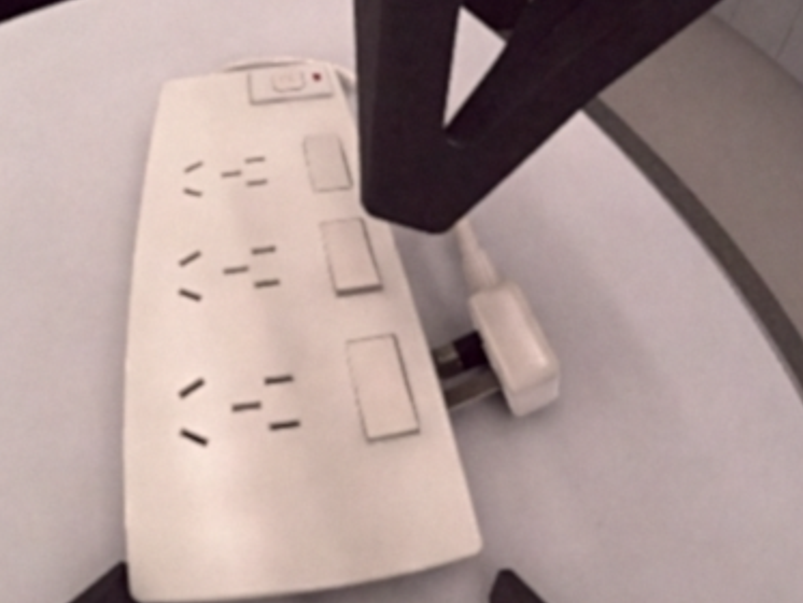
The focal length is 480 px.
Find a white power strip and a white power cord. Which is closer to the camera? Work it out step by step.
White power strip: at (252, 179), depth ≈ 16.9 cm
White power cord: at (511, 330), depth ≈ 12.3 cm
Compare the depths: 12.3 < 16.9
Answer: white power cord
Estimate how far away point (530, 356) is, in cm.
11.7
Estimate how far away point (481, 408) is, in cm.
14.3
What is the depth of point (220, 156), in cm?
17.7
